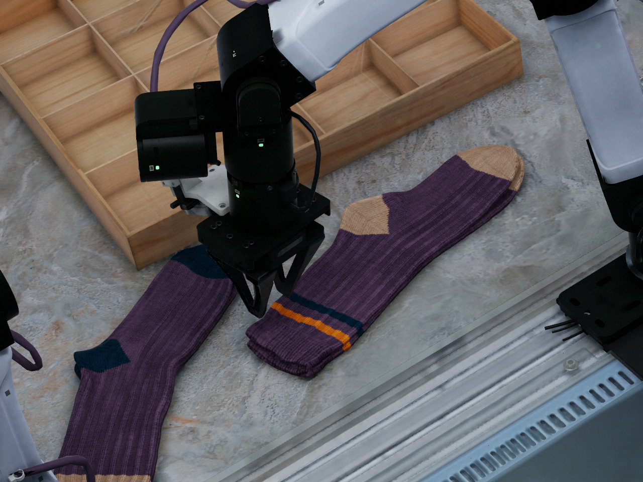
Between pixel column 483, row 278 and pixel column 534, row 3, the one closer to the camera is pixel column 534, row 3.
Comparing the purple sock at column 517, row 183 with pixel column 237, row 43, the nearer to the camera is pixel column 237, row 43.
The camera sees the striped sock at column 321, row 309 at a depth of 1.78 m.
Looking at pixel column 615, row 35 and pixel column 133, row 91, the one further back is pixel column 133, row 91.
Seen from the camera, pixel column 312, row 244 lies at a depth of 1.67 m.
